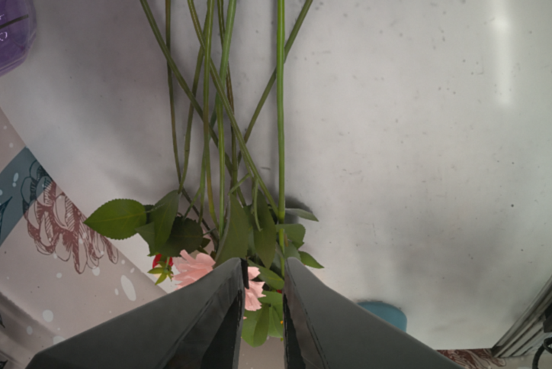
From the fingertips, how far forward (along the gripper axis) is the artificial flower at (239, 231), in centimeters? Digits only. 7.1
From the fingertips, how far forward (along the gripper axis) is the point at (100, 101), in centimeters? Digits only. 14.7
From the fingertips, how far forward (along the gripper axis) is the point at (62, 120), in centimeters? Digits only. 18.0
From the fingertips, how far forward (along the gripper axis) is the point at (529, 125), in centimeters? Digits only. 4.0
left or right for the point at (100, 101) left
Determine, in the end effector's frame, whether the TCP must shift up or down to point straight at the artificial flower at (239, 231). down
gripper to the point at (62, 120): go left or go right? left
